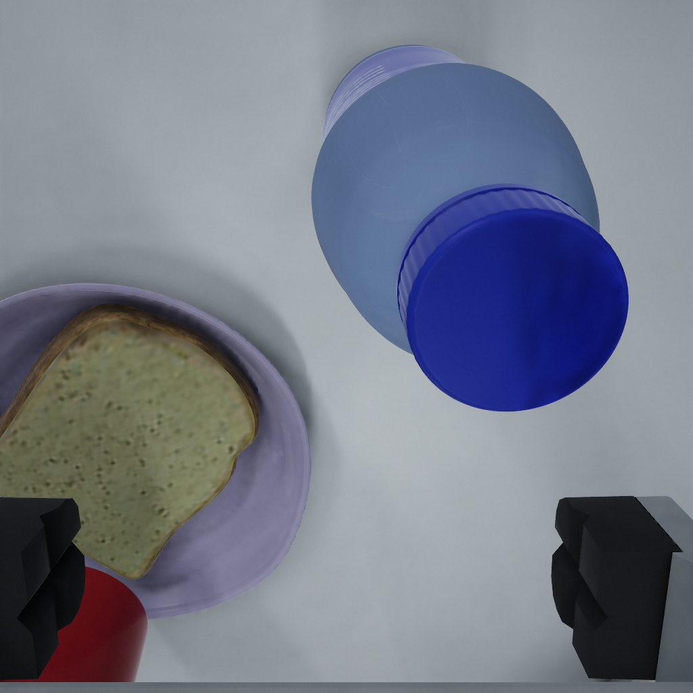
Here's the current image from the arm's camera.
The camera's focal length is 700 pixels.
Which one is farther, camera-wise: point column 98, row 425 or point column 310, row 678? -> point column 310, row 678
Which one is farther, camera-wise: point column 251, row 187 or point column 247, row 522? -> point column 247, row 522
Which one is farther, camera-wise: point column 555, row 392 or point column 571, row 15? -> point column 571, row 15
depth of point column 298, row 447
I need it in meters. No need to be exact. -> 0.35 m
Please compute the straight-line distance between point column 571, row 15 and point column 98, row 425. I need it in meters. No need to be exact. -> 0.28 m
I'd like to know the distance between point column 310, row 678 and point column 247, row 522. I need it in meters. No need to be exact. -> 0.14 m
how far away is point column 298, row 447 from point column 555, row 392
I need it in meters. No need to be exact. -> 0.23 m
